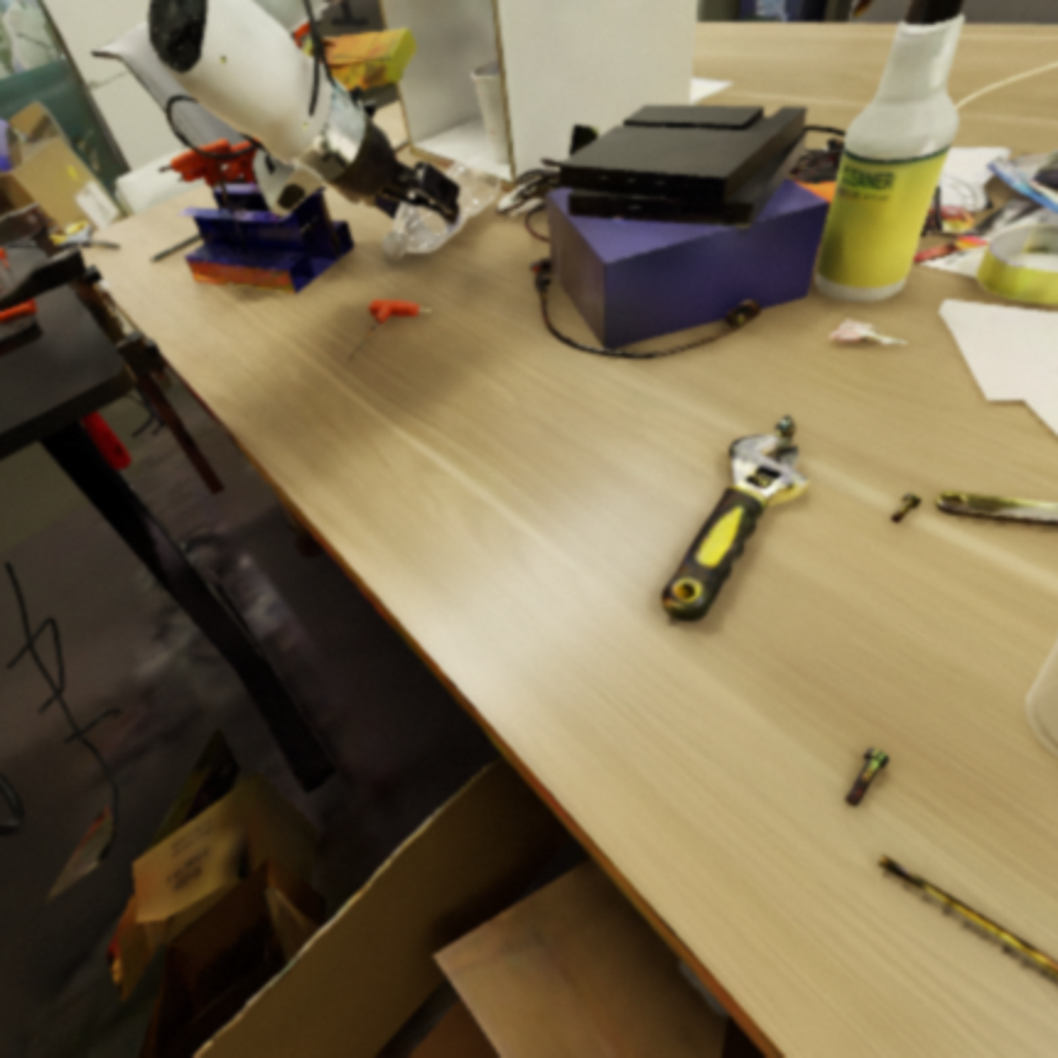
Measure the width of the spray bottle at (904, 131) from the image. Answer in a sentence.
The physical width of the spray bottle at (904, 131) comes out to 7.2 centimetres.
Say how far the spray bottle at (904, 131) is from the white sheet at (1015, 362). Answer in a sentence.
The distance separating the spray bottle at (904, 131) and the white sheet at (1015, 362) is roughly 18.3 centimetres.
How far is the spray bottle at (904, 131) from me, looking through this camera? Answer in a sentence.
From the lens, the spray bottle at (904, 131) is about 45.3 centimetres away.
